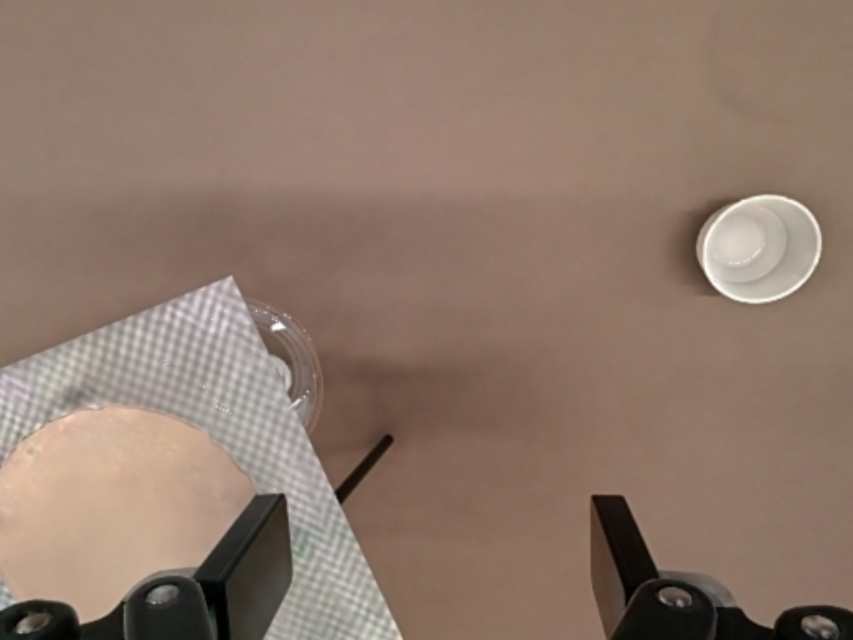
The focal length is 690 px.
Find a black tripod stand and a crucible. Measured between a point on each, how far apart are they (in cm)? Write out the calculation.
Black tripod stand: at (347, 487), depth ≈ 26.5 cm
Crucible: at (736, 258), depth ≈ 29.5 cm
Offset in the image plane ≈ 18.6 cm
Depth offset = 29.5 - 26.5 = 3.0 cm
Distance = sqrt(offset in the image plane^2 + depth offset^2) = sqrt(18.6^2 + 3.0^2) = 18.8 cm
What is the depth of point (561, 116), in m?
0.288
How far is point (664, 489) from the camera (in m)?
0.321
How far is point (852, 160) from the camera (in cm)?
28.7
